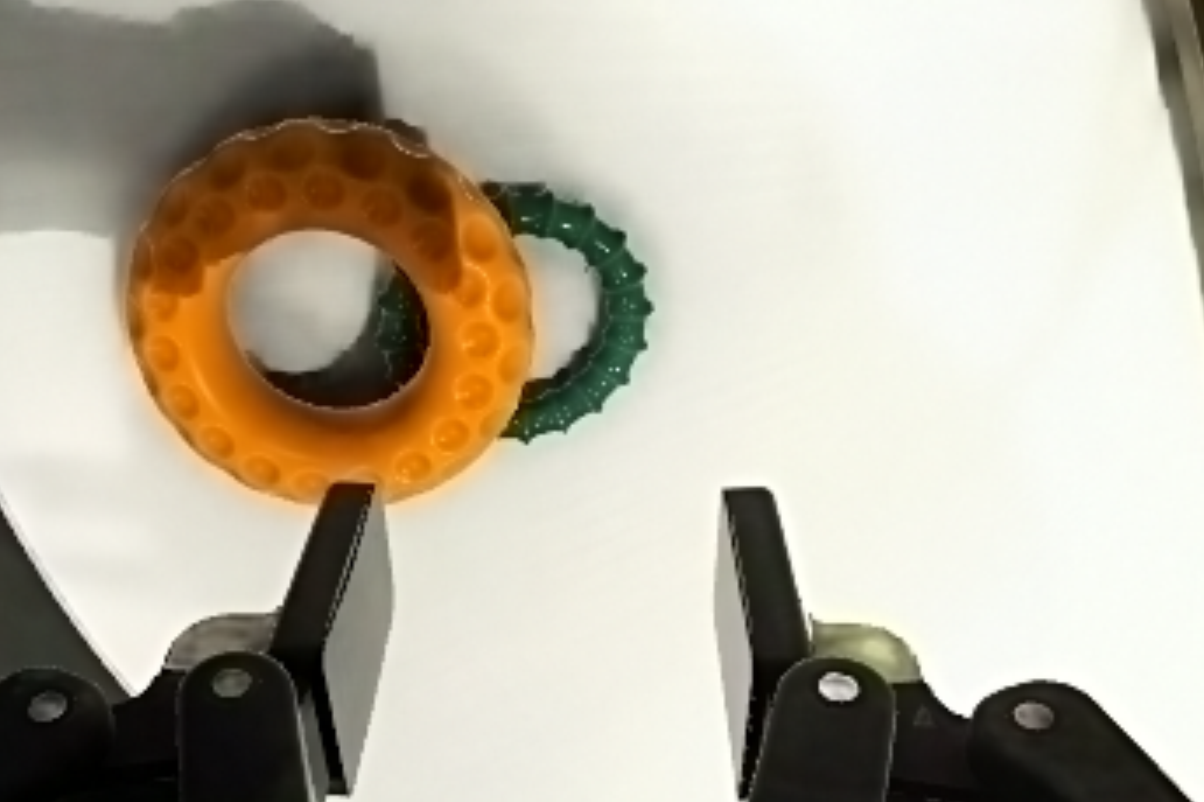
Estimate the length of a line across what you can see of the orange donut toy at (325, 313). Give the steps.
Actual size ≈ 8.6 cm
Edges: (126, 313), (532, 313)
Apparent size = 532 - 126 = 406 px
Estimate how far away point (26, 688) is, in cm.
9.9
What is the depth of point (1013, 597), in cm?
34.6
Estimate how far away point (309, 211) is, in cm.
21.3
